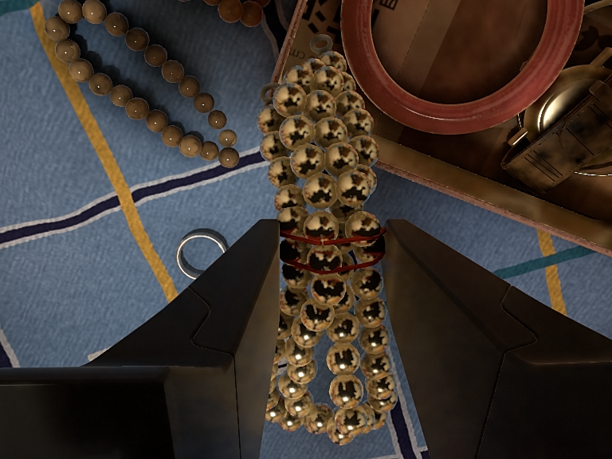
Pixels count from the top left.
Along the camera's viewing axis, the pink bangle near (x=468, y=114) is 19 centimeters out.
The camera sees the pearl necklace near (x=325, y=85) at a depth of 11 centimeters.
The offset in depth of the spot at pixel (x=272, y=439) relative to the spot at pixel (x=100, y=114) is 5 centimeters.
The pink tin box near (x=574, y=226) sits 19 centimeters from the camera.
The camera sees the silver ring near (x=179, y=249) at a depth of 22 centimeters.
Relative to the camera, the bead bracelet near (x=54, y=25) sits at a depth of 18 centimeters.
The spot at pixel (x=25, y=355) has a depth from the camera of 24 centimeters.
The spot at pixel (x=484, y=176) has a depth from the camera of 21 centimeters.
